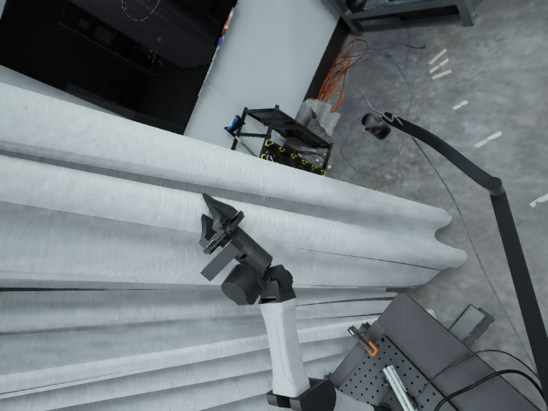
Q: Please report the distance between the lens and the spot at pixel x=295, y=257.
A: Roughly 38.2 inches.
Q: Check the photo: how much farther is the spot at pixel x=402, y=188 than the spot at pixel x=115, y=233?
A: Roughly 45.5 inches.
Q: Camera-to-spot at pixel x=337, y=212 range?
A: Roughly 43.5 inches.
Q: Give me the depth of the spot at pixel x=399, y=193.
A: Roughly 71.4 inches.
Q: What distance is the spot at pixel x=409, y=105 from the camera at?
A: Roughly 74.5 inches.
